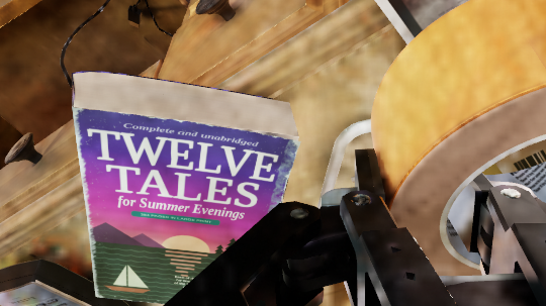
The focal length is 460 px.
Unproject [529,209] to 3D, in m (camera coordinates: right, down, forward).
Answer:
(0.066, 0.015, 0.114)

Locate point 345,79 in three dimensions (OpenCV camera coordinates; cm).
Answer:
(3.7, -3.7, 23.1)

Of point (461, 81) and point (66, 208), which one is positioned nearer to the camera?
point (461, 81)

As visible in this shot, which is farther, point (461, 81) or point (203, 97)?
point (203, 97)

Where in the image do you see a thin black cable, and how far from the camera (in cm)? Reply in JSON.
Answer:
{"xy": [132, 11], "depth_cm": 58.1}

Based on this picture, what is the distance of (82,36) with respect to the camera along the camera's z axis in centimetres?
63.9

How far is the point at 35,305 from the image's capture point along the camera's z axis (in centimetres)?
35.5

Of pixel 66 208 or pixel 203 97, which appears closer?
pixel 203 97

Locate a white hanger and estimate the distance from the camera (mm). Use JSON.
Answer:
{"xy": [341, 148], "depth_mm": 257}

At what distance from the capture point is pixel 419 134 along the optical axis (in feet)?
0.43

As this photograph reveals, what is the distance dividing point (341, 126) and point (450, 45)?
121 millimetres

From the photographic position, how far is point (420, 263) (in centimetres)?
9.1

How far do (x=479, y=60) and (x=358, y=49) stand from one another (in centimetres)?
9.8

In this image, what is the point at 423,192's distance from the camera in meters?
0.14

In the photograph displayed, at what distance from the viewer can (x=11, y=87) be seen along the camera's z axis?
2.344 ft

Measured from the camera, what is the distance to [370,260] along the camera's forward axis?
0.309ft

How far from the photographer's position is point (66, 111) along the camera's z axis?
0.74 metres

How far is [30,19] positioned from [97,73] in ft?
1.52

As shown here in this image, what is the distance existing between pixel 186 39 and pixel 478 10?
268 millimetres
